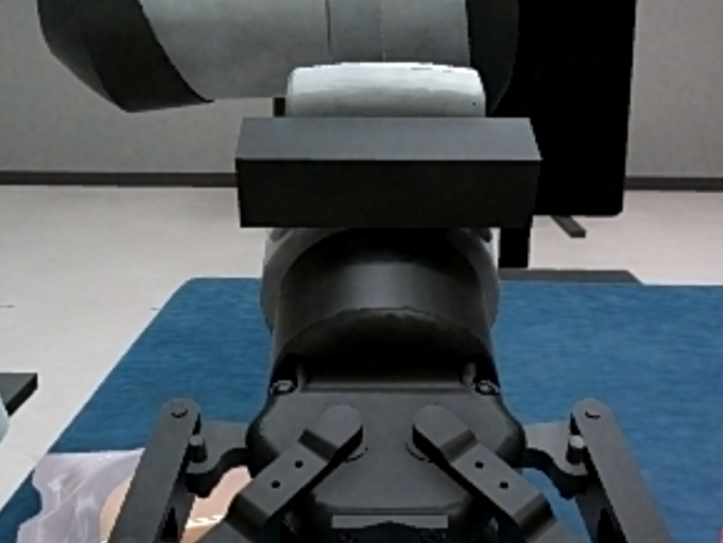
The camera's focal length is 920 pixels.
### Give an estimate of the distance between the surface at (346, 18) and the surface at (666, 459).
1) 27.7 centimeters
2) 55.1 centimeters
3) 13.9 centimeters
1) 27.7 centimeters

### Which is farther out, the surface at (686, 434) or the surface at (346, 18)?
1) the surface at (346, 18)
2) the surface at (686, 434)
2) the surface at (686, 434)

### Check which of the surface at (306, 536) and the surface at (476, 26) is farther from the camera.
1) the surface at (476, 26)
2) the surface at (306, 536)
1) the surface at (476, 26)

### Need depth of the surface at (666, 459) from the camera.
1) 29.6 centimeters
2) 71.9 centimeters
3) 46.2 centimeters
3) 46.2 centimeters

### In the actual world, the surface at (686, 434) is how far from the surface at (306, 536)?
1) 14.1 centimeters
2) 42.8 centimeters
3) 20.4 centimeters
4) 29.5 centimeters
4) 29.5 centimeters

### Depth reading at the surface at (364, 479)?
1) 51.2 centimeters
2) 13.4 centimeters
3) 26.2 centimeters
3) 26.2 centimeters

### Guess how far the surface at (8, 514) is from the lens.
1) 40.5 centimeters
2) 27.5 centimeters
1) 40.5 centimeters

